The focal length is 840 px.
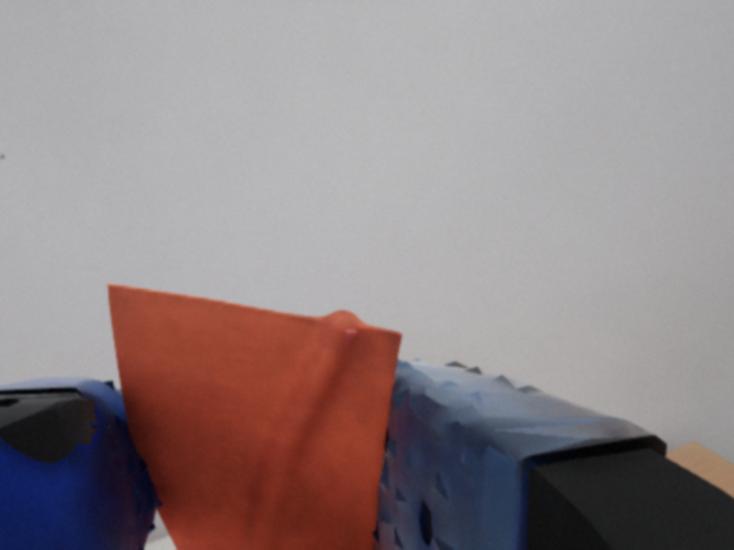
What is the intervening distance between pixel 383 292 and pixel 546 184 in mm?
166

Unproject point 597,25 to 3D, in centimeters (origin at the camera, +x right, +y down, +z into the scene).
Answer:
(18.1, -19.6, 66.5)

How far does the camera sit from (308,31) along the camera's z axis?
0.56 metres

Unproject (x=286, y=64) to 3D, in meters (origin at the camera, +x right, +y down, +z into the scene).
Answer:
(-0.054, -0.141, 0.561)

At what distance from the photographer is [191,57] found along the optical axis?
1.742 feet

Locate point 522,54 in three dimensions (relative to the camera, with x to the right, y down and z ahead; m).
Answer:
(0.118, -0.168, 0.643)

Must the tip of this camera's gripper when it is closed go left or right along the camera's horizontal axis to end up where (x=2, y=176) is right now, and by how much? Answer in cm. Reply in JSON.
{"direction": "left", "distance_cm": 21.2}

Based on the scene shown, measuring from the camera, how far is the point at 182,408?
6.3 centimetres

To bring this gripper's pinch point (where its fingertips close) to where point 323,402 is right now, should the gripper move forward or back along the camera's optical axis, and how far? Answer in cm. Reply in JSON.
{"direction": "back", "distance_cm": 2.1}

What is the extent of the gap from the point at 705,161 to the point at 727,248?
100mm

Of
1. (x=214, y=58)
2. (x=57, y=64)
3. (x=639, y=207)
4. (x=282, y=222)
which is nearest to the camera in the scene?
(x=57, y=64)

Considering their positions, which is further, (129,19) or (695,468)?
(695,468)

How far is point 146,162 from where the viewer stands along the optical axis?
0.54m

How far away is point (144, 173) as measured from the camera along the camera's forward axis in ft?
1.77

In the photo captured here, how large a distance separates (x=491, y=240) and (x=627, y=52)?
188mm

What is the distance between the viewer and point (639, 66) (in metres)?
0.70

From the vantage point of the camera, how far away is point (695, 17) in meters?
0.71

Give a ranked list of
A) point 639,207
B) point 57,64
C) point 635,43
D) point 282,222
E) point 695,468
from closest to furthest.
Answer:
1. point 57,64
2. point 282,222
3. point 635,43
4. point 639,207
5. point 695,468

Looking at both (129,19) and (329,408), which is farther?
(129,19)

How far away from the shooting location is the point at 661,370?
83.0 cm

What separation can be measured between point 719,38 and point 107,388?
0.77m

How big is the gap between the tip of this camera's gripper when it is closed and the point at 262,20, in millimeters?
501

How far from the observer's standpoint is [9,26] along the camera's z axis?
1.570ft

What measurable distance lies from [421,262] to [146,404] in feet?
1.97

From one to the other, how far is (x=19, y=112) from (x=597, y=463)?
51.2cm

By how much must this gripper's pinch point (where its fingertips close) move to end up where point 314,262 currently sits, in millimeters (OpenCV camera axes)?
(-29, -21, 539)

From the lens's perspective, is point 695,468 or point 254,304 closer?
point 254,304
